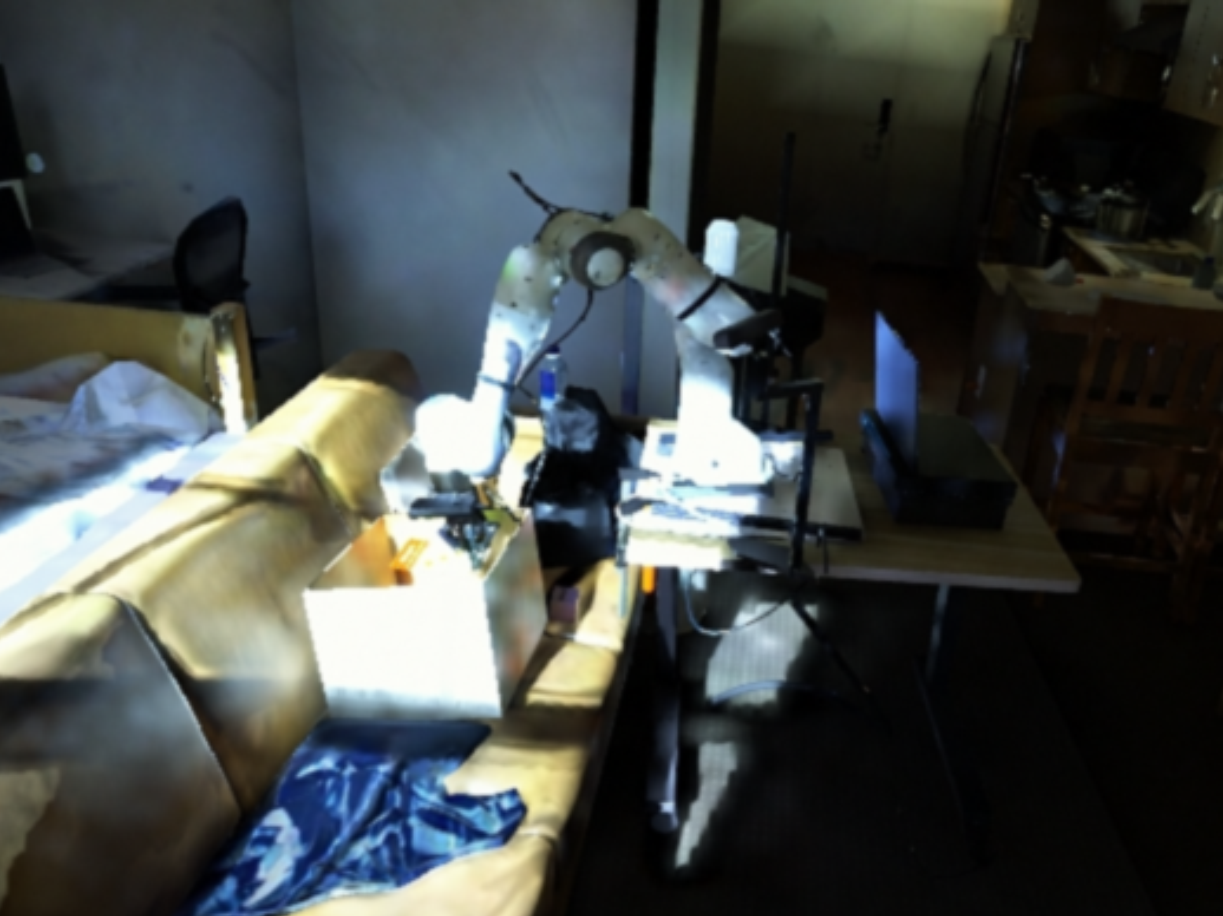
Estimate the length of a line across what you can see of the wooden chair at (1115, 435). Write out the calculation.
Actual size: about 59.6 cm
Opposite edges: (1036, 412), (1218, 466)
Size in the image = sqrt((1218 - 1036)^2 + (466 - 412)^2) = 190 px
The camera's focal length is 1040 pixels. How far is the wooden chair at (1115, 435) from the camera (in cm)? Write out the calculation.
Distance from the camera = focal length * actual size / size in the image = 1040 * 59.6 / 190 = 326.2 cm
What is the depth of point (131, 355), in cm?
229.0
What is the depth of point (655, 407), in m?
3.938
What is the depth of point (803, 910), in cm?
216.0
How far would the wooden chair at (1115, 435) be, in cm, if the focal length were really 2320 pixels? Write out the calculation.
Distance from the camera = focal length * actual size / size in the image = 2320 * 59.6 / 190 = 727.7 cm
